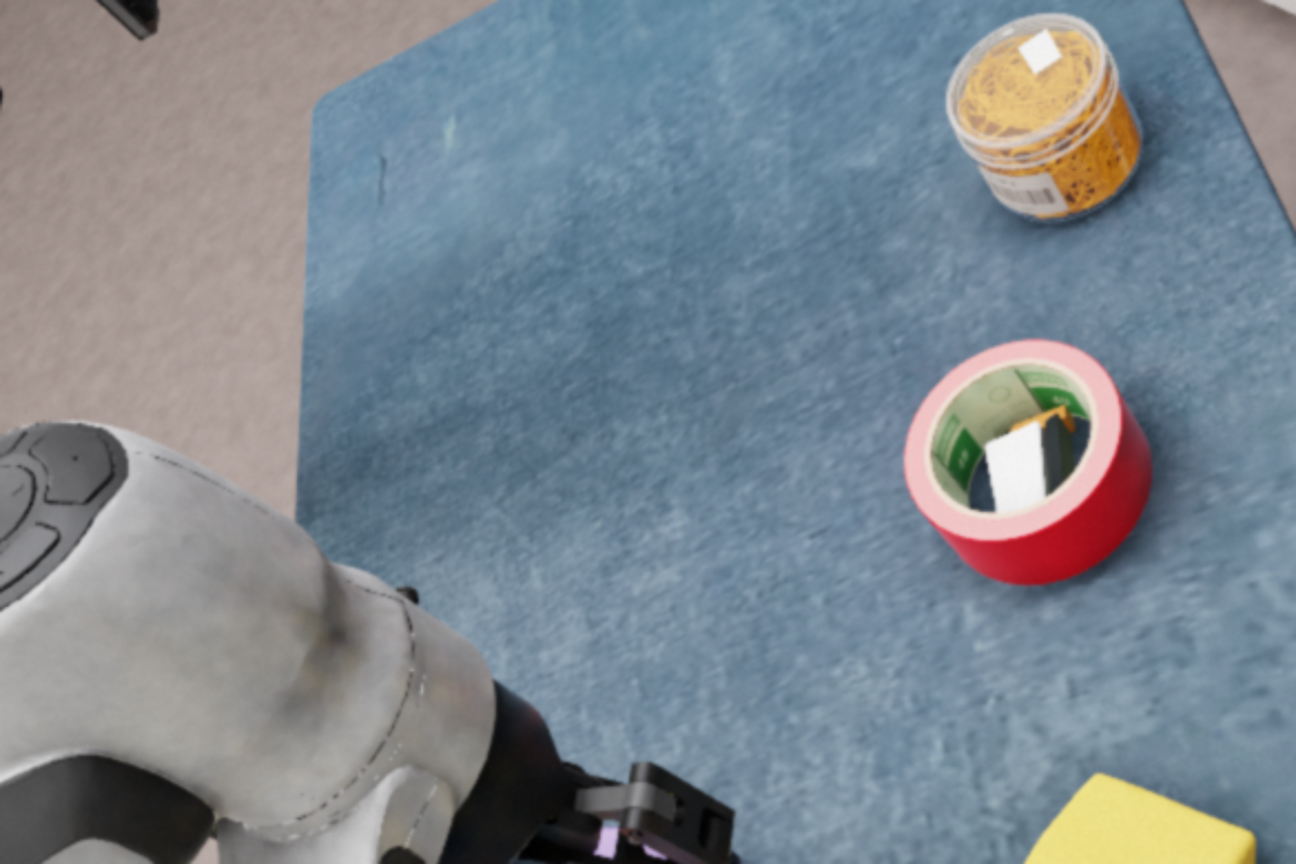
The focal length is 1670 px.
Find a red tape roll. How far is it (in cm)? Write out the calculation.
Position in the image: (947, 426)
Edges: (957, 366), (1102, 560)
Size in pixels = sqrt((1102 - 957)**2 + (560 - 366)**2) = 242 px
True size ~ 11.0 cm
Depth = focal length * true size / size in pixels = 1670 * 11.0 / 242 = 75.9 cm
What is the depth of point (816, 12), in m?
1.014
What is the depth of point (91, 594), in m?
0.436
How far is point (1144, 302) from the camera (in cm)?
79.1
